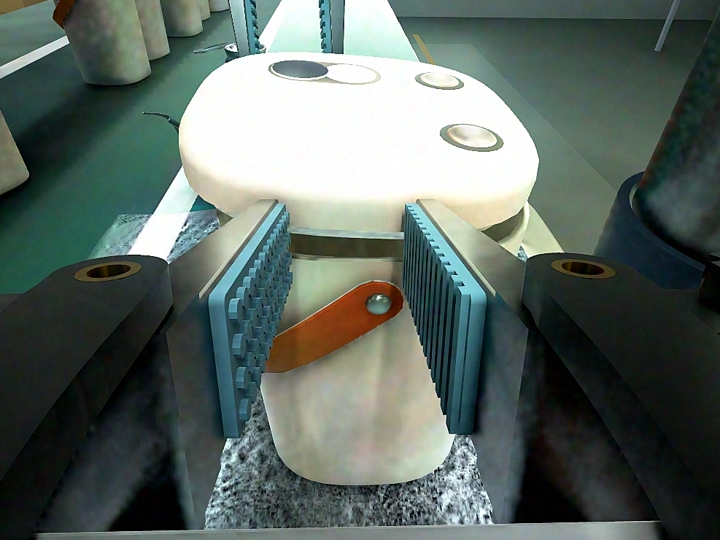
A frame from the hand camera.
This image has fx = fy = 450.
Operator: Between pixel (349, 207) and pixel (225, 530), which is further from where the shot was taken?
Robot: Pixel (349, 207).
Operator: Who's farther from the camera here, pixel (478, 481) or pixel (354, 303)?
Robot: Pixel (478, 481).
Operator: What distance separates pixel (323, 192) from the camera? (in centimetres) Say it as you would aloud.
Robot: Eleven centimetres.
